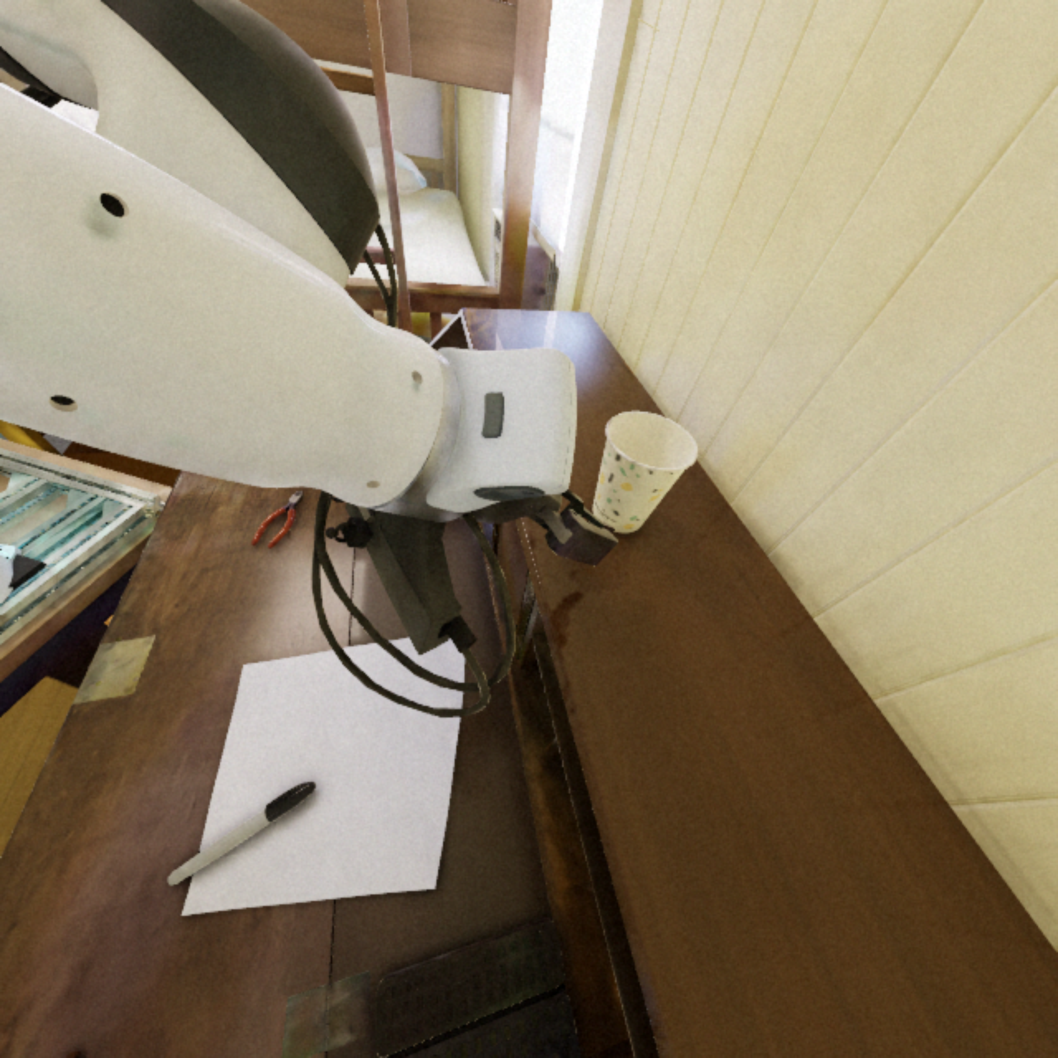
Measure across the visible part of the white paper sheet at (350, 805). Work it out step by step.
True size ≈ 27.8 cm
Opposite edges: (218, 773), (444, 829)
Size in pixels = √((444 − 218)² + (829 − 773)²) = 233 px
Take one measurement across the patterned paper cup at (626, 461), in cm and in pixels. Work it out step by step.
True size ≈ 7.7 cm
Opposite edges: (605, 443), (665, 494)
Size in pixels = √((665 − 605)² + (494 − 443)²) = 79 px
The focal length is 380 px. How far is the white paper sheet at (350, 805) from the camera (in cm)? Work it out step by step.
Distance from the camera = focal length × true size / size in pixels = 380 × 27.8 / 233 = 45.3 cm
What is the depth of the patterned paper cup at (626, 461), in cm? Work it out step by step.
Distance from the camera = focal length × true size / size in pixels = 380 × 7.7 / 79 = 37.0 cm
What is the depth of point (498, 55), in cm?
81.3
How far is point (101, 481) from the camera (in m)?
0.72
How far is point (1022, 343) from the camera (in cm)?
24.8
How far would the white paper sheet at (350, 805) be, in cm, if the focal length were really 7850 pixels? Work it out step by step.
Distance from the camera = focal length × true size / size in pixels = 7850 × 27.8 / 233 = 936.6 cm
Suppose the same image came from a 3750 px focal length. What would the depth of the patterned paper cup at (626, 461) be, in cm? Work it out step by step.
Distance from the camera = focal length × true size / size in pixels = 3750 × 7.7 / 79 = 365.5 cm
